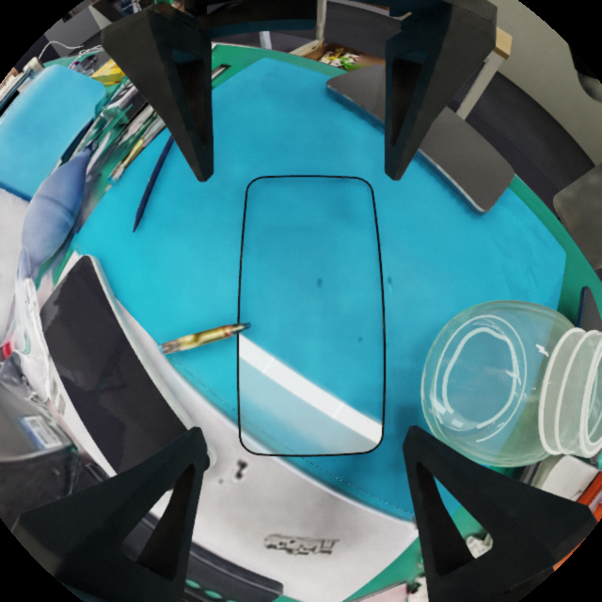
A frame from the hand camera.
Q: the screen protector at (324,356) how wide
Give it in cm.
A: 7 cm
Q: Checking: how far is the screen protector at (324,356) from the crumpled clear wrapper at (17,344)? Give it in cm.
A: 25 cm
Q: Does the dark grey phone at (469,166) or the white flat slab at (226,508) sit farther from the camera?
A: the dark grey phone
